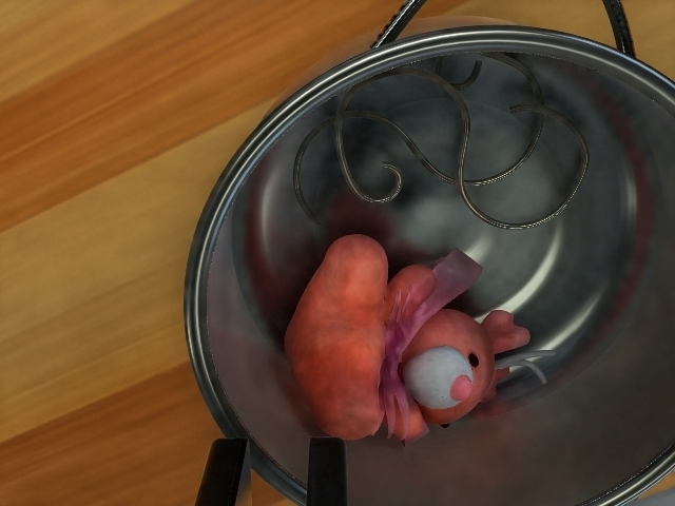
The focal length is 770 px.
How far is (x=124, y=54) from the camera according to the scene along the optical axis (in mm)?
201

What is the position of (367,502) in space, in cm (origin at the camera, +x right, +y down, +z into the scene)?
(0.7, 6.0, 18.6)

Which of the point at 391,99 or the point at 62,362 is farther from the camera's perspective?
the point at 62,362

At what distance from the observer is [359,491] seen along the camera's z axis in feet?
0.617

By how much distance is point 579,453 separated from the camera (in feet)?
0.635

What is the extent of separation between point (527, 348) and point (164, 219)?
11.3 centimetres

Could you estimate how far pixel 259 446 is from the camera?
173 mm

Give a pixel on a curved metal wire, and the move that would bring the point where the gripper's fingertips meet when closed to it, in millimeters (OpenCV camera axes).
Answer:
[366,197], offset (20, -60, 51)

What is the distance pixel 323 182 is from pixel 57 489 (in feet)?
0.459

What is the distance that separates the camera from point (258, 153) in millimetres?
146

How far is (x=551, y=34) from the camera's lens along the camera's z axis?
0.449 ft

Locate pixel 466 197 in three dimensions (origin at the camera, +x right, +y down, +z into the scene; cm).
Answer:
(3.5, -1.5, 20.7)

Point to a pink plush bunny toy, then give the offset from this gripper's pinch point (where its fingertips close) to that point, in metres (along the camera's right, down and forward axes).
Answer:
(363, 352), offset (0.018, -0.020, 0.035)

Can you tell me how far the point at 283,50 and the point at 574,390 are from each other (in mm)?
122

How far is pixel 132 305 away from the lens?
229mm

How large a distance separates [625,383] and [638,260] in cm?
3.5

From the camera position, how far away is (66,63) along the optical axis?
20.2cm

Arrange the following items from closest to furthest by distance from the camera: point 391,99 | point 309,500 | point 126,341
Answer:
point 309,500 < point 391,99 < point 126,341

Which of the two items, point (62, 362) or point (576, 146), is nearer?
point (576, 146)
